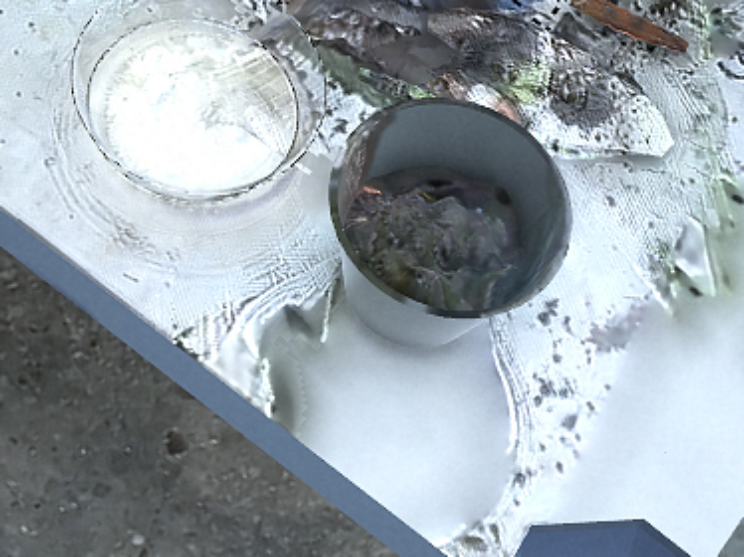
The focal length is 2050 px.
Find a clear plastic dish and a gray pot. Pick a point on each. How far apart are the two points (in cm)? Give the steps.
Clear plastic dish: at (239, 98), depth: about 118.5 cm
Gray pot: at (446, 191), depth: about 112.6 cm
Difference across the image: about 13.1 cm
Depth difference = 118.5 - 112.6 = 5.9 cm
Total distance = sqrt(difference across the image^2 + depth difference^2) = sqrt(13.1^2 + 5.9^2) = 14.4 cm
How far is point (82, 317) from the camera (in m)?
1.738
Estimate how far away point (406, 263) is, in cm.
108.6
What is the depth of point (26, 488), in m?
1.658
